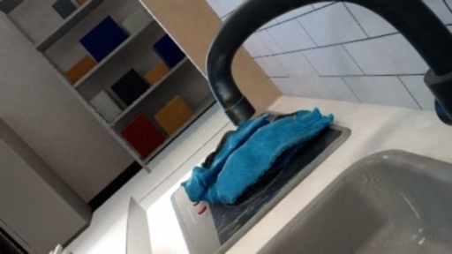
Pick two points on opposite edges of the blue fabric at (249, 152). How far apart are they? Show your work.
Real size ≈ 16.8 cm
Opposite edges: (189, 201), (303, 110)
Size in pixels = √((303 − 189)² + (201 − 110)²) = 146 px
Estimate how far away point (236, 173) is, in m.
0.468
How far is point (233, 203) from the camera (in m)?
0.481
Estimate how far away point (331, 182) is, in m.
0.368
